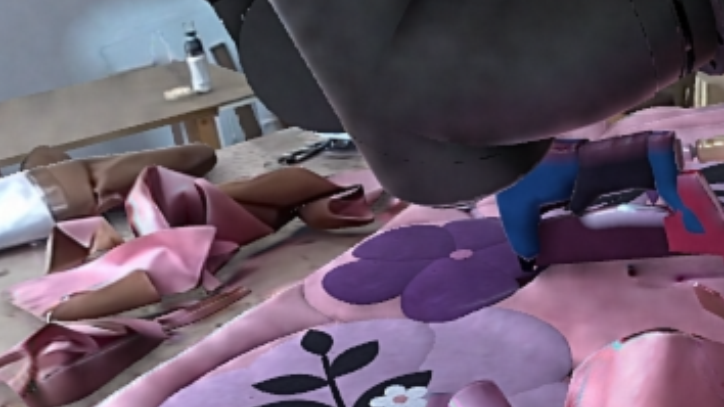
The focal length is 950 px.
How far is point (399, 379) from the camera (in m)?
0.762
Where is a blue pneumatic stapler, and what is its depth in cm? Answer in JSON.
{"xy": [604, 166], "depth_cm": 83.4}
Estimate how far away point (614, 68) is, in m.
0.292
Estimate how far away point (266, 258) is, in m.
1.351
